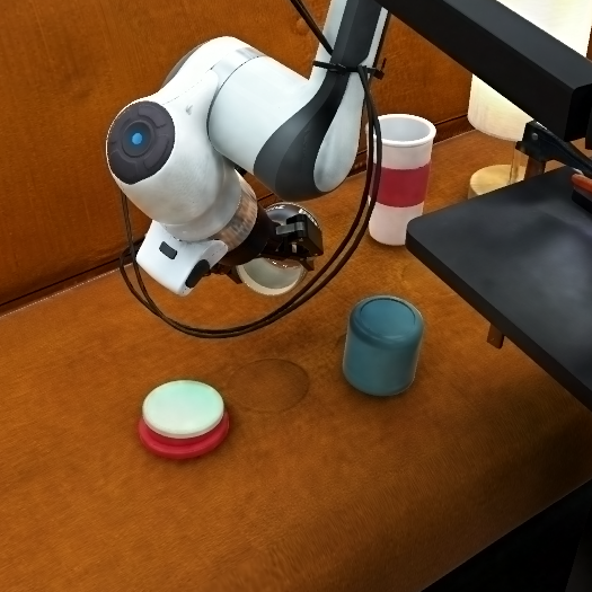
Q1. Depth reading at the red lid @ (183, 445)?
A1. 111.8 centimeters

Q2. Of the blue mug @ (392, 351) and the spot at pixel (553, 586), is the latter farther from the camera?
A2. yes

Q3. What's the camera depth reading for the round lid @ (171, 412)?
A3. 113.1 centimeters

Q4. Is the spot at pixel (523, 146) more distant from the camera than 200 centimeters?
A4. no

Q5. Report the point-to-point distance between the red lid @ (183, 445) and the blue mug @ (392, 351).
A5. 24.4 centimeters

